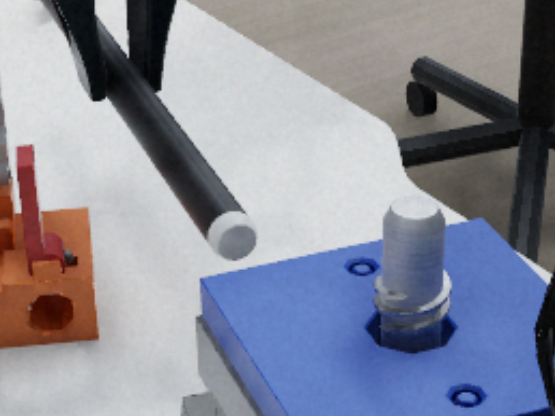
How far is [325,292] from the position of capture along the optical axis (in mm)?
433

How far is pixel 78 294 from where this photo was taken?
1.861ft

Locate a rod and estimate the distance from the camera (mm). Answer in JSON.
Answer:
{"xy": [188, 179], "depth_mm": 499}

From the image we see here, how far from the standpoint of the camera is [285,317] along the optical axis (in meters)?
0.422

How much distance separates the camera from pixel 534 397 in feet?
1.276

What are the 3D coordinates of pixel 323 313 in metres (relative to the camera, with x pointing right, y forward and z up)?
(0.012, 0.424, -0.028)

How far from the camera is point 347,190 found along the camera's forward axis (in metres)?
0.673

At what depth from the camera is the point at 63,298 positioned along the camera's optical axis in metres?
0.592

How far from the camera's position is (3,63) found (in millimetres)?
793

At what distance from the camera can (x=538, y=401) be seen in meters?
0.387
